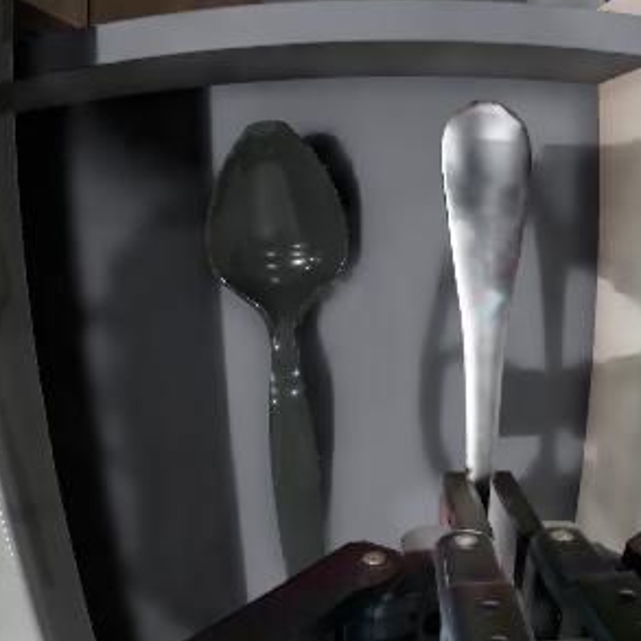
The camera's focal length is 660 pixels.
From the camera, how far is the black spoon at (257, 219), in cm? It's about 26.9 cm away.
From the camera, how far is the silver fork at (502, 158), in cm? It's about 14.6 cm away.
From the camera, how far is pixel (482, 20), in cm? It's about 19.6 cm away.
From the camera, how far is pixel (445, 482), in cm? It's about 15.5 cm away.
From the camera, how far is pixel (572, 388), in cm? It's about 28.9 cm away.
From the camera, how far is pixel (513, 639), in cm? It's about 8.0 cm away.
